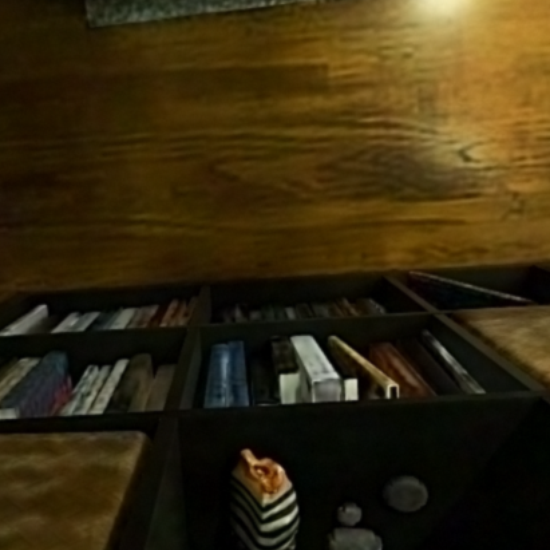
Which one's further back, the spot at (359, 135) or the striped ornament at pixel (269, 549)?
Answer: spot at (359, 135)
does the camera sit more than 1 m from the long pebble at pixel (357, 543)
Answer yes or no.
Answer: no
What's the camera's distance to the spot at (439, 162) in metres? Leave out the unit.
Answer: 1.3
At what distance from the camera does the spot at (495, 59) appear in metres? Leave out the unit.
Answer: 1.3
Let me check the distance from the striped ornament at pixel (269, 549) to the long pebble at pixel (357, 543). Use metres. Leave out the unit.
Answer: 0.1
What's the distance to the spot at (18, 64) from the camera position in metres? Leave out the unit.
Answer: 1.3
